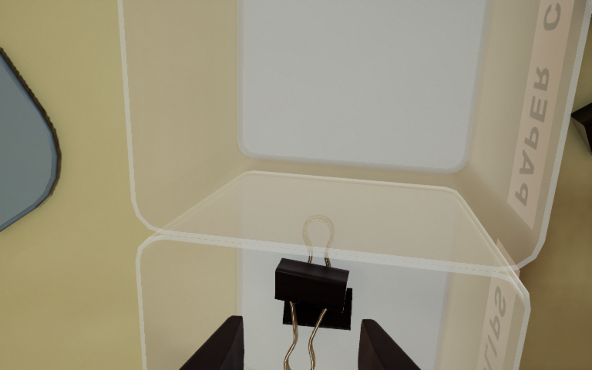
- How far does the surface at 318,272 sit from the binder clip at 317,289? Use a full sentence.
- The surface at 318,272 lies at a distance from the binder clip at 317,289 of about 5 mm.
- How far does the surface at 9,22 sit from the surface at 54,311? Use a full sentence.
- The surface at 9,22 lies at a distance from the surface at 54,311 of about 97 mm.
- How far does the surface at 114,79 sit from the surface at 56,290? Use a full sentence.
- The surface at 114,79 lies at a distance from the surface at 56,290 of about 79 mm.
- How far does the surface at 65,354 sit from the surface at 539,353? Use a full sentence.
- The surface at 65,354 lies at a distance from the surface at 539,353 of about 160 mm.
